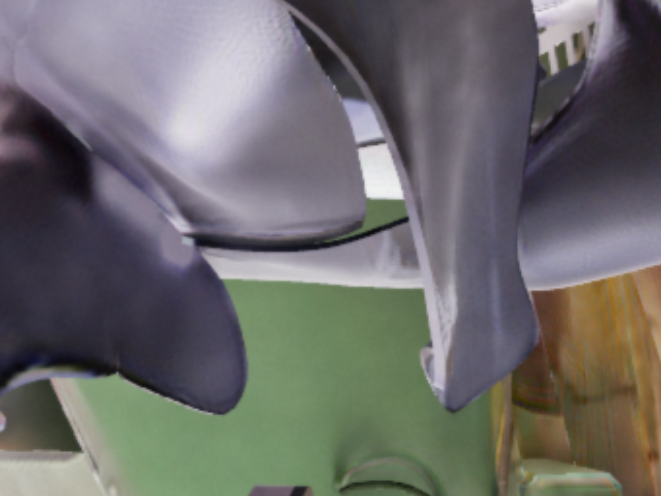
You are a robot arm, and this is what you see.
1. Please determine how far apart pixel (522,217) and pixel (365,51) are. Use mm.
142 mm
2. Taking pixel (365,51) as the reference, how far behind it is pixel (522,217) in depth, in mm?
133 mm
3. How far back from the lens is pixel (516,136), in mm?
286 mm
